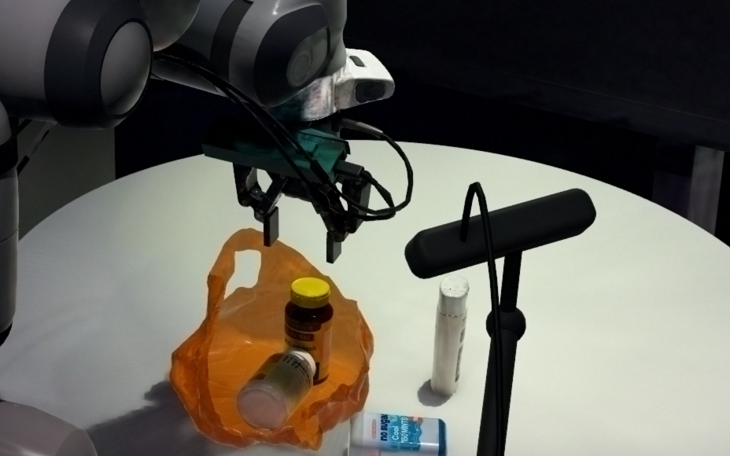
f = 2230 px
<question>Which is the more faraway one, the shampoo bottle at x=450, y=353 or the spot at x=499, y=417?</question>
<answer>The shampoo bottle at x=450, y=353</answer>
<question>Which is the more faraway one, the mint container at x=429, y=455 or the spot at x=128, y=5?</question>
<answer>The mint container at x=429, y=455</answer>
<question>Which is the more faraway one, the spot at x=119, y=144 or the white bottle at x=273, y=410?</question>
<answer>The spot at x=119, y=144</answer>
<question>i need the depth for the spot at x=561, y=352
Roughly is fine.</question>
<answer>Roughly 2.4 metres</answer>
<question>Judge whether the spot at x=133, y=230 lies more than 1.9 metres away from the camera.</question>
<answer>Yes</answer>
<question>Along the viewing direction, how far away is the spot at x=602, y=440? Roughly is fine.</question>
<answer>Roughly 2.3 metres</answer>
<question>Measure how far the white bottle at x=273, y=410 and the shampoo bottle at x=450, y=353 are from each other. Roughly is fine.</question>
<answer>Roughly 0.2 metres</answer>
